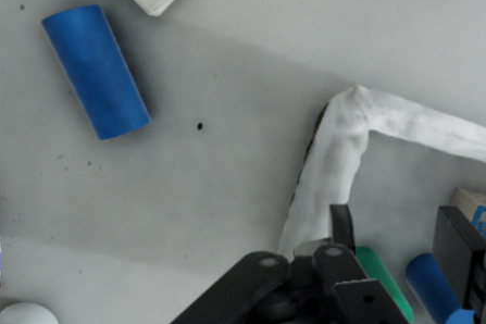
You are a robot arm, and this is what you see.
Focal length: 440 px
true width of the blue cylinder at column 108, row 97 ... 3 cm
